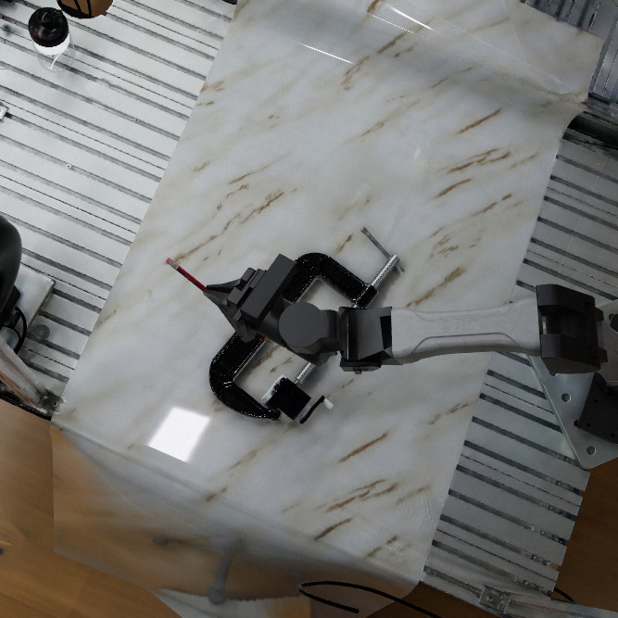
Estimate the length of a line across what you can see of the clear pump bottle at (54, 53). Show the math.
True span ≈ 6.3 cm
Endpoints: (37, 58), (74, 48)
Apparent span = sqrt((74 - 37)^2 + (58 - 48)^2) = 38 px
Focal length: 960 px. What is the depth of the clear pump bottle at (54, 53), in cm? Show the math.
Depth = focal length * true span / apparent span = 960 * 6.3 / 38 = 159.2 cm
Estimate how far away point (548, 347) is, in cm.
112.1
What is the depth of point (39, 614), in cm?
207.1
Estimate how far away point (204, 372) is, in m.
1.498
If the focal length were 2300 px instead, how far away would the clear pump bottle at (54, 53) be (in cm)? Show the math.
Depth = focal length * true span / apparent span = 2300 * 6.3 / 38 = 381.3 cm
